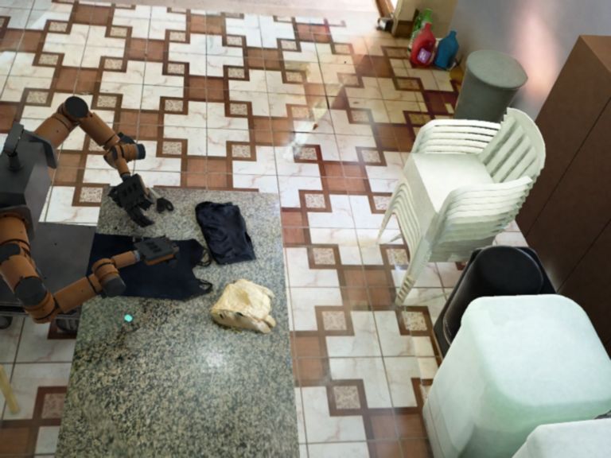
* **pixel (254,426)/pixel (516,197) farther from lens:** pixel (516,197)
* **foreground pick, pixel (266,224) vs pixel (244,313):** pixel (244,313)
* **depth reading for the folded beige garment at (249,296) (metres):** 2.75
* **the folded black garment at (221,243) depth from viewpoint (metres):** 2.96
